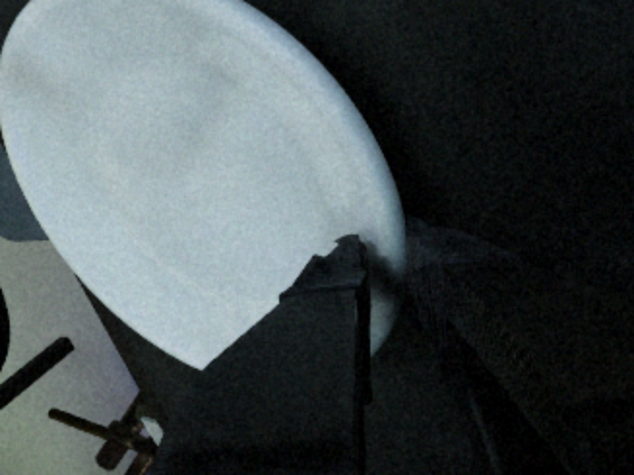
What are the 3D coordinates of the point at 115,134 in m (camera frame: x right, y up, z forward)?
(-0.044, 0.023, 0.171)

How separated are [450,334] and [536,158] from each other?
0.042 m

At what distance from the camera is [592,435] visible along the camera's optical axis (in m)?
0.070

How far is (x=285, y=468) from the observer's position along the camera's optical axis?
0.072 meters

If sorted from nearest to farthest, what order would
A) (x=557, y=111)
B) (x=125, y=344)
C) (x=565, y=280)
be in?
(x=565, y=280)
(x=557, y=111)
(x=125, y=344)

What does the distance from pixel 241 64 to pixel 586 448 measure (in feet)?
0.300

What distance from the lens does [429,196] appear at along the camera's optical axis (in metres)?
0.167

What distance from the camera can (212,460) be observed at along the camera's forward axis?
0.241 feet

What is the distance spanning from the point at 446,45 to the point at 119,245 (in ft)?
0.305

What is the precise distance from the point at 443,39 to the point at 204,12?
4.5cm

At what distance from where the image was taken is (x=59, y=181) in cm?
18.3

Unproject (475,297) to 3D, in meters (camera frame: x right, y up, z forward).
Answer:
(0.021, -0.008, 0.104)

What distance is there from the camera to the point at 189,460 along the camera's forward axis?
7.4 centimetres

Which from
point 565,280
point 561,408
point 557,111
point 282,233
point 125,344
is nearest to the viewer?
point 561,408

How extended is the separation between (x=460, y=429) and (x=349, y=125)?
104mm

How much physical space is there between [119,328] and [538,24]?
190mm

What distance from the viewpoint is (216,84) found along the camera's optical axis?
0.148m

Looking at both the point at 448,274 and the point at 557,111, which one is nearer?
the point at 448,274

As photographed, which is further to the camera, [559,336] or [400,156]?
[400,156]

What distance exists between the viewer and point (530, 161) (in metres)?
0.150

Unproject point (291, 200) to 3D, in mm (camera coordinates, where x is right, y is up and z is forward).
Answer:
(-5, 7, 156)

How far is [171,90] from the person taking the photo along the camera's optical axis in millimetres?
155

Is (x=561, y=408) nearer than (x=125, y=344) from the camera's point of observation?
Yes
